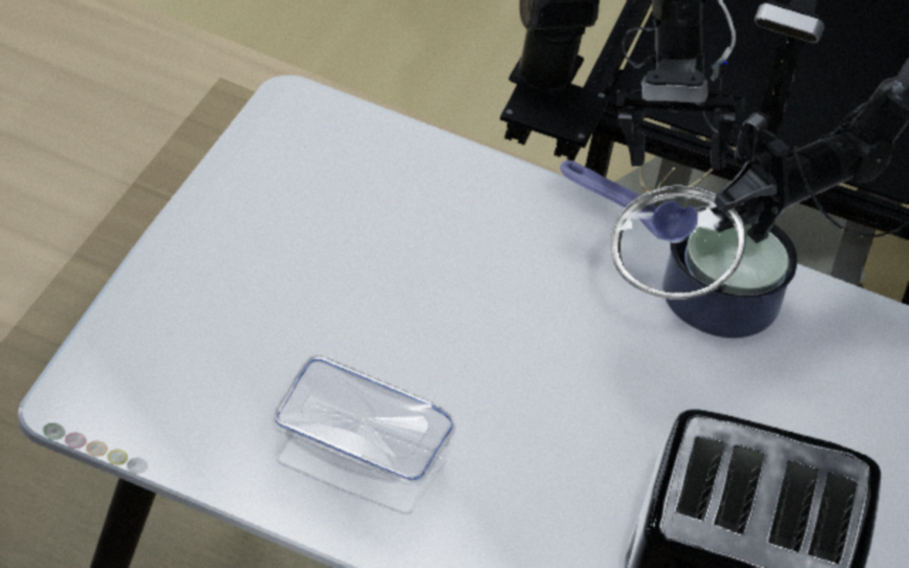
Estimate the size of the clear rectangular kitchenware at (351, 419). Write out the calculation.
Real size ≈ 20.7 cm
Edge pixels: (285, 391), (445, 460)
Size in the image = sqrt((445 - 285)^2 + (460 - 391)^2) = 174 px
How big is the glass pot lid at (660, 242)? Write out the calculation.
Real size ≈ 16.7 cm
Edge pixels: (610, 242), (745, 242)
Size in the image = 745 - 610 = 135 px
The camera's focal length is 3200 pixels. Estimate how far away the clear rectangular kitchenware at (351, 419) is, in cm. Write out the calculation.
Distance = focal length * real size / size in the image = 3200 * 20.7 / 174 = 380.7 cm
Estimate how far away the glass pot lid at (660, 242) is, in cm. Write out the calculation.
Distance = focal length * real size / size in the image = 3200 * 16.7 / 135 = 395.9 cm
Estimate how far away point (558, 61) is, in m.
4.346
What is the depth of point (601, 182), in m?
4.108
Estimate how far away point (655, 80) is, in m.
3.808
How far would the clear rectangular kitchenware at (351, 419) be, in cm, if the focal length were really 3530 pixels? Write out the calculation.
Distance = focal length * real size / size in the image = 3530 * 20.7 / 174 = 419.9 cm
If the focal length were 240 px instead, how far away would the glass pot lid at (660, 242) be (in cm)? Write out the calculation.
Distance = focal length * real size / size in the image = 240 * 16.7 / 135 = 29.7 cm
